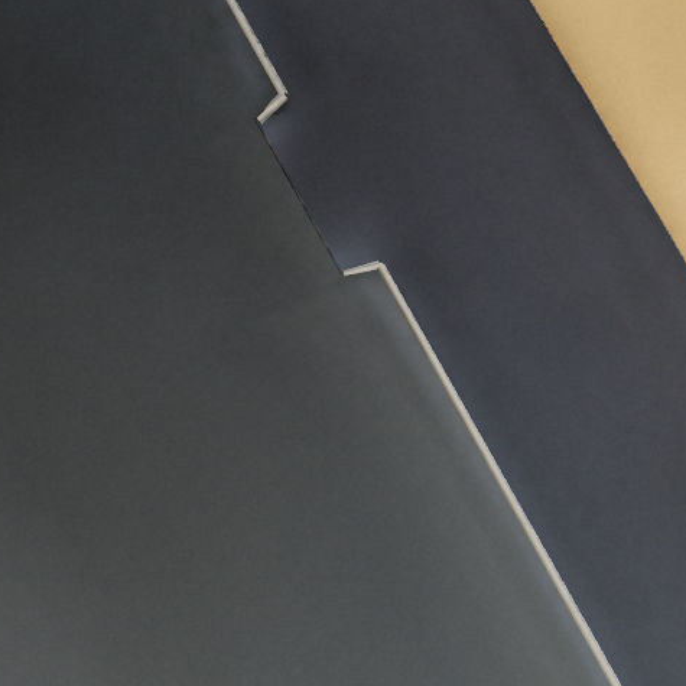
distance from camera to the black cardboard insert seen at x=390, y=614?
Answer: approximately 46.3 centimeters
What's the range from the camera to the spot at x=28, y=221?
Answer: approximately 48.3 centimeters
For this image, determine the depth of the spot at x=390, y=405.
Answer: approximately 47.2 centimeters
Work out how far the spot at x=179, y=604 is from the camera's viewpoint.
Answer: approximately 46.4 centimeters
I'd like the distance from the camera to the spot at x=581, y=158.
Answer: approximately 49.4 centimeters
